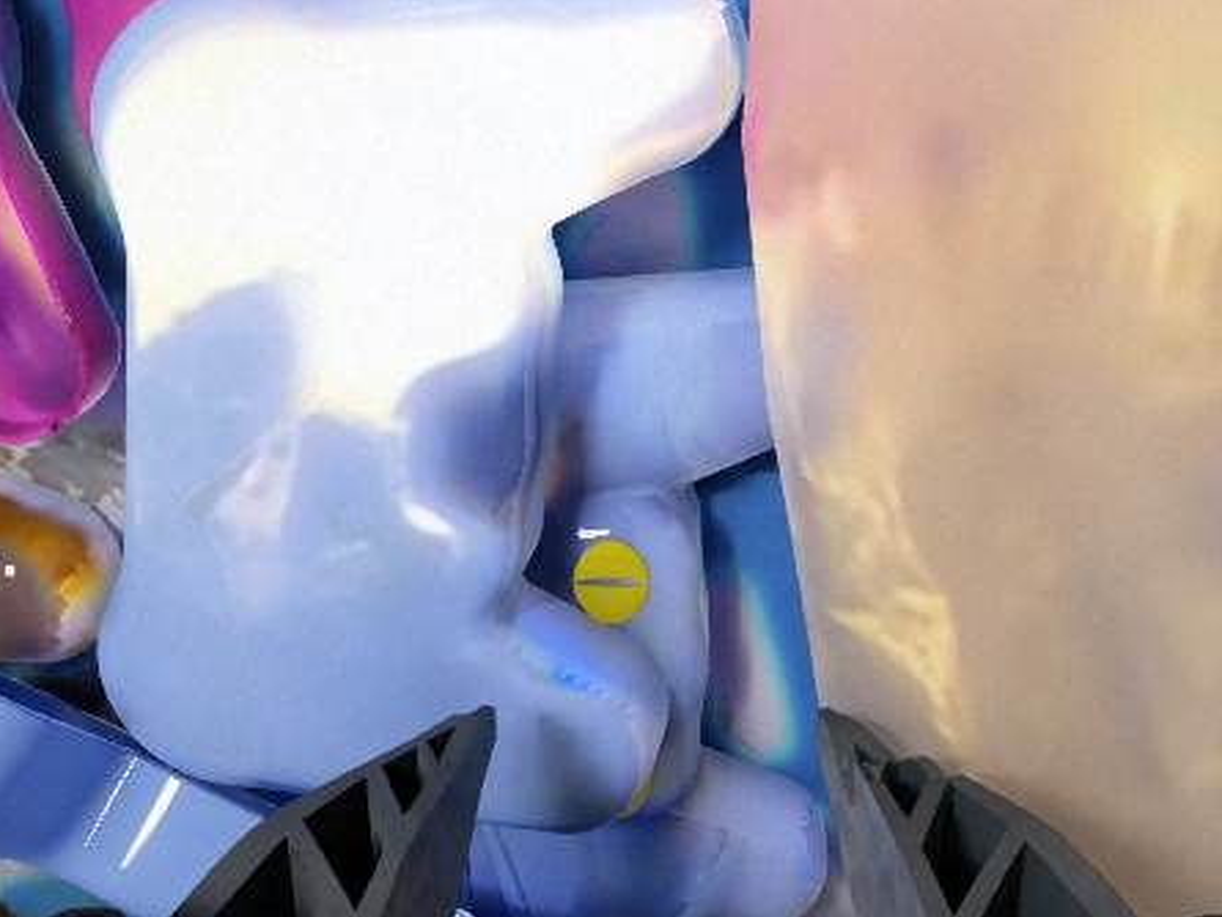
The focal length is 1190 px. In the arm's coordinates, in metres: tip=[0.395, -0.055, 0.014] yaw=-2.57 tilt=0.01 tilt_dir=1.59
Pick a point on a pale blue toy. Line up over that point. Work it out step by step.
Pale blue toy: at (311, 300)
Where the gripper would land: (656, 594)
Error right in the picture ≈ -0.044 m
Error up in the picture ≈ 0.051 m
Picture right, in the arm's axes = (cos(yaw), sin(yaw)) = (cos(-2.57), sin(-2.57)) = (-0.841, -0.541)
Picture up, in the arm's axes = (-sin(yaw), cos(yaw)) = (0.541, -0.841)
Move = error right × picture right + error up × picture up = -0.044 × (-0.841, -0.541) + 0.051 × (0.541, -0.841) = (0.065, -0.019) m
New position = tip + move = (0.395, -0.055) + (0.065, -0.019) = (0.460, -0.074) m
Length of the move = √(0.065² + (-0.019)²) = 0.068 m
Lined up before moving (within 0.02 m)? 0.068 ≥ 0.02, so no
